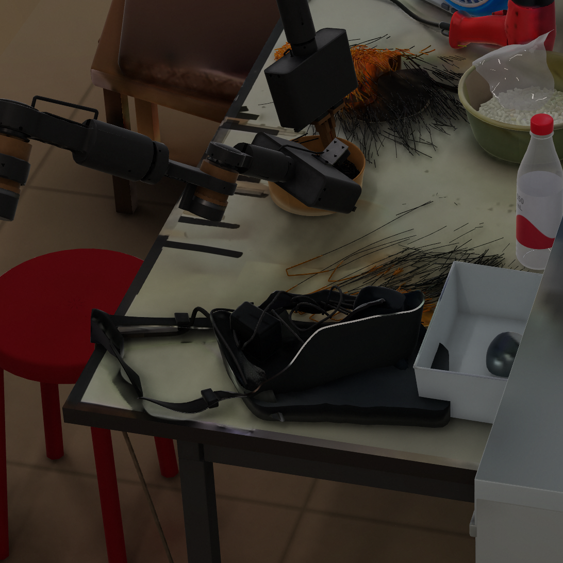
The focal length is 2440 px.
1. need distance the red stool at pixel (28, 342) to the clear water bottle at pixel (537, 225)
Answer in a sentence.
A string stretched from the red stool at pixel (28, 342) to the clear water bottle at pixel (537, 225) would measure 0.88 meters.
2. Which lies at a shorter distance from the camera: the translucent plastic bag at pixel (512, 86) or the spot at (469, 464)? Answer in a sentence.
Weighing the translucent plastic bag at pixel (512, 86) against the spot at (469, 464) for camera distance, the nearer is the spot at (469, 464).
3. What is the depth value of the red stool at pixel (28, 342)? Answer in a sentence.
The camera is separated from the red stool at pixel (28, 342) by 3.74 meters.
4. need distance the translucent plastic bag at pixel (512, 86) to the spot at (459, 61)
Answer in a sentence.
The vector from the translucent plastic bag at pixel (512, 86) to the spot at (459, 61) has a length of 0.21 meters.
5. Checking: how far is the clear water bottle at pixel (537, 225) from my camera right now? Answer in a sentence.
The depth of the clear water bottle at pixel (537, 225) is 3.27 meters.
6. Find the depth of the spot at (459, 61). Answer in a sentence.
The z-distance from the camera to the spot at (459, 61) is 3.77 meters.
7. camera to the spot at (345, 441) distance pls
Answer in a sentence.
The distance from the camera to the spot at (345, 441) is 3.05 meters.
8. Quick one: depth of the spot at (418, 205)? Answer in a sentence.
The distance from the camera to the spot at (418, 205) is 3.46 meters.
